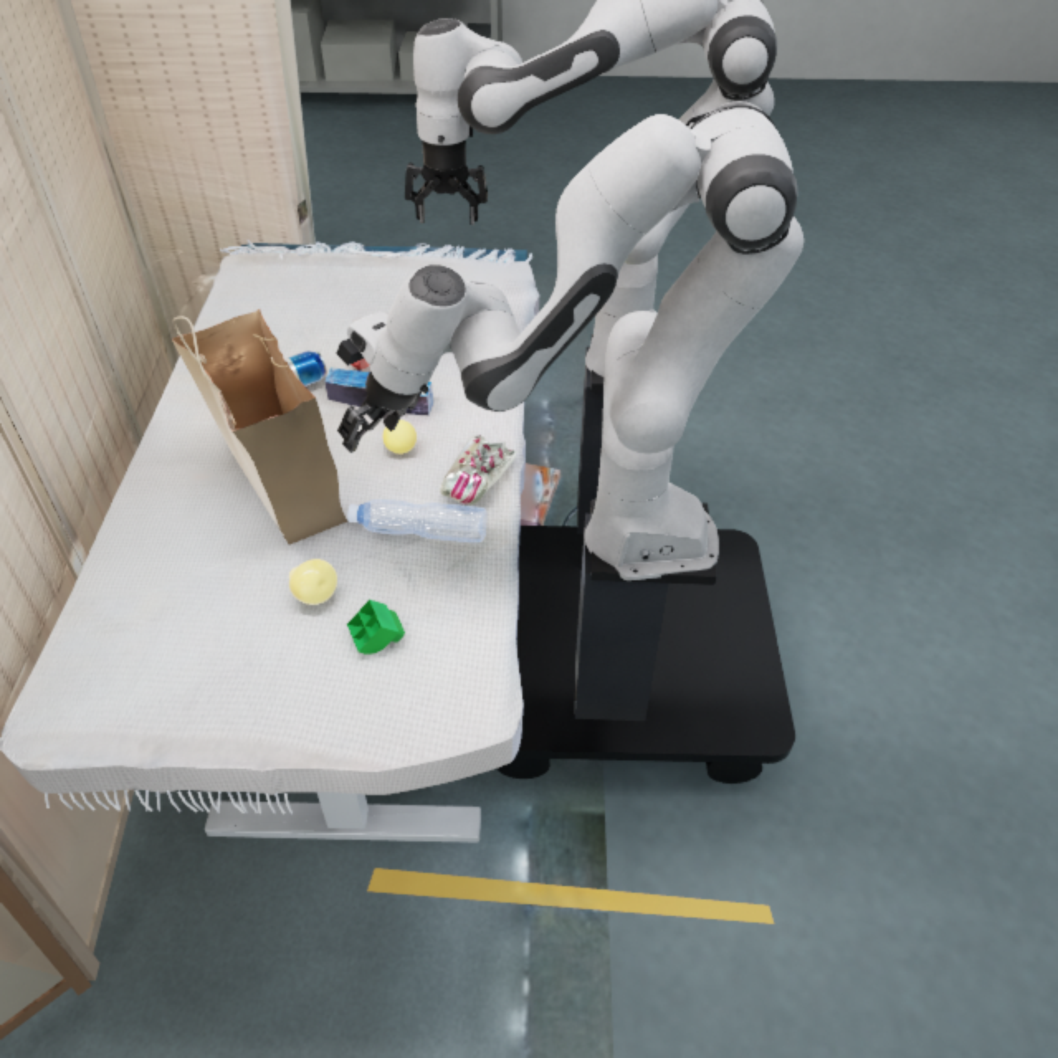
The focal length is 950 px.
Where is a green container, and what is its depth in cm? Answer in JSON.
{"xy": [376, 635], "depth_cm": 143.4}
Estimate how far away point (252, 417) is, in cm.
175.5
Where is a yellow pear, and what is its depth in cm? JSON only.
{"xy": [305, 587], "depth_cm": 147.7}
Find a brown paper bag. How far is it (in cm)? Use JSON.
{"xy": [290, 473], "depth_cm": 151.5}
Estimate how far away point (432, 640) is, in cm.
148.0
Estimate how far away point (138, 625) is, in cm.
149.5
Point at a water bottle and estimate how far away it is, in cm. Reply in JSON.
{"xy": [455, 518], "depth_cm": 158.4}
